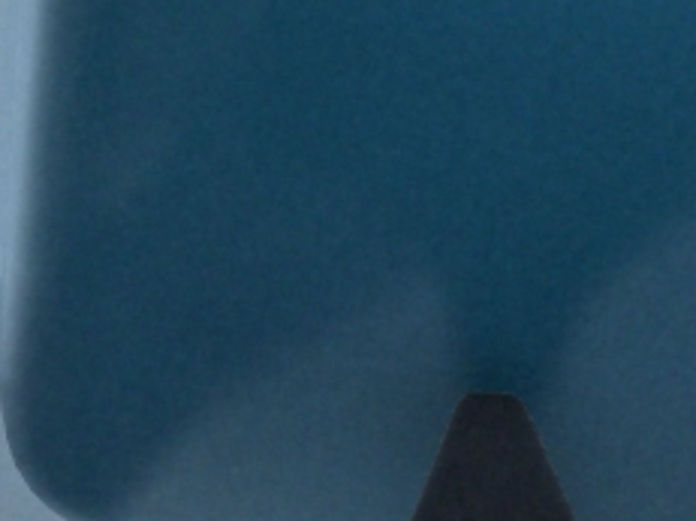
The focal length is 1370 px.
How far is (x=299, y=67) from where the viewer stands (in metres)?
0.088

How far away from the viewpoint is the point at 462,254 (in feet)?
0.319

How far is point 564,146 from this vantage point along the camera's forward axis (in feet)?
0.293

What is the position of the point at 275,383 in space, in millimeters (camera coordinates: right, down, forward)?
(-6, 10, 110)

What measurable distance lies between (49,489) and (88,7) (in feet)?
0.196

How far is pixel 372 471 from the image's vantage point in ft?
0.389

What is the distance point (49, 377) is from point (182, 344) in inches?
0.69

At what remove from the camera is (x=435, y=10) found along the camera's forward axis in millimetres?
84

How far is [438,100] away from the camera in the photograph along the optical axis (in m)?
0.088

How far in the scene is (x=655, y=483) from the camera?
115 millimetres

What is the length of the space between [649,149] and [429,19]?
0.017m

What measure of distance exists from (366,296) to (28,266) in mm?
31

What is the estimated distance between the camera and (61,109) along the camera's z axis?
3.91 inches

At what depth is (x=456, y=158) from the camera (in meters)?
0.091

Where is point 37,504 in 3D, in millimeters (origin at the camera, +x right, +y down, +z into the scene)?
(-81, 64, 375)

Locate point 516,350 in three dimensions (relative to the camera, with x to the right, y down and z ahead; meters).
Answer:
(0.013, 0.007, 0.104)
